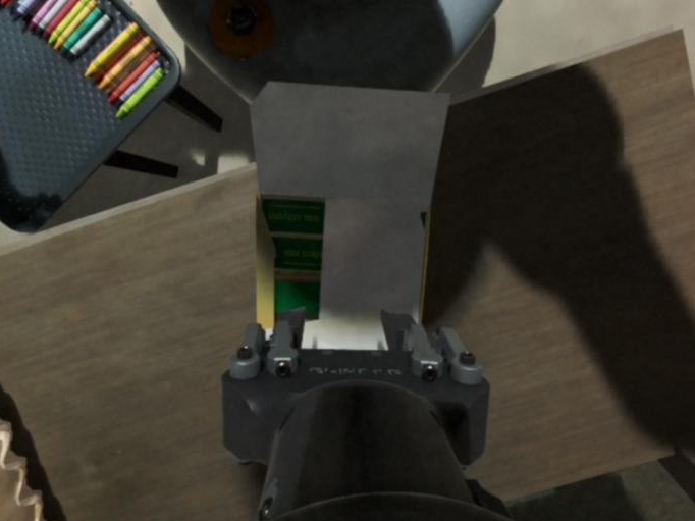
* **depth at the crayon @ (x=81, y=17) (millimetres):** 399
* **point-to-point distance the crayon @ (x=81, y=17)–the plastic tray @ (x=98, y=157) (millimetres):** 169
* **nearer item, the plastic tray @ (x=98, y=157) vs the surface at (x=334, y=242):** surface at (x=334, y=242)
